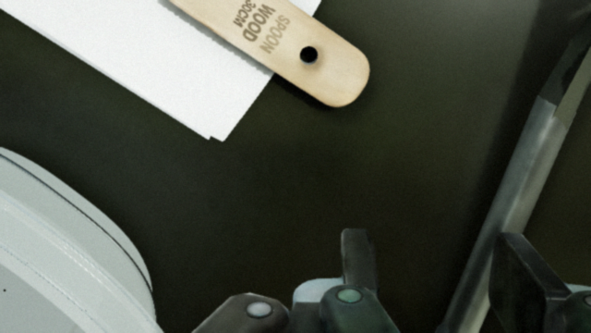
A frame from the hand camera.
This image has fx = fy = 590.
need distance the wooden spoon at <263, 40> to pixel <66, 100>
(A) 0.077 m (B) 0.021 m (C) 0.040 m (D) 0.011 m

A

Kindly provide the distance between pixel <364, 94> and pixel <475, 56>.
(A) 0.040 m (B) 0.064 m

A

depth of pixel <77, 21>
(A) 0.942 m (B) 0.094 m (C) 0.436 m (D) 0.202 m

D

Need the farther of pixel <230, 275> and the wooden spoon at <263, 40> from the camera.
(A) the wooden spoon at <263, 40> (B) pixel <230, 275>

B

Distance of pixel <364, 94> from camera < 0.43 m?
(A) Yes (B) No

A

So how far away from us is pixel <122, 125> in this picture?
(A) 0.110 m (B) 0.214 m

B

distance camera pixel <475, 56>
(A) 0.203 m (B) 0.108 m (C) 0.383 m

A

